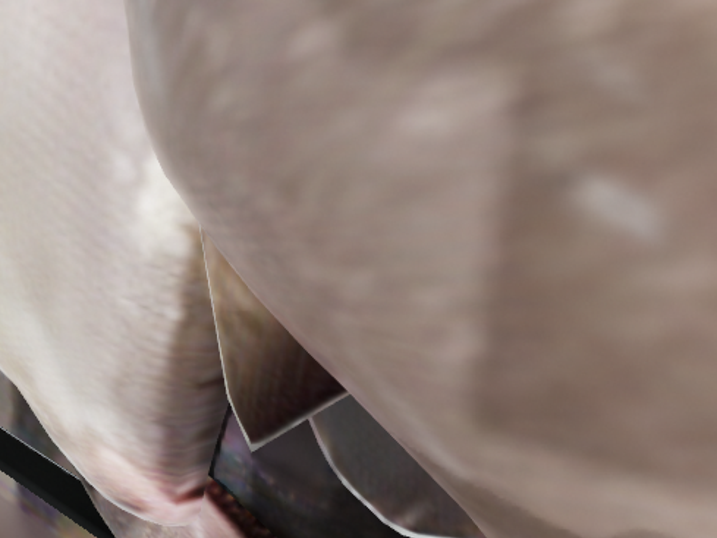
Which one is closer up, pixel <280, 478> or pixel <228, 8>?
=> Pixel <228, 8> is closest.
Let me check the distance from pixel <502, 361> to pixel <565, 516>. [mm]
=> Looks like 17 mm.
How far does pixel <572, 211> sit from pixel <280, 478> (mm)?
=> Around 121 mm, point to point.
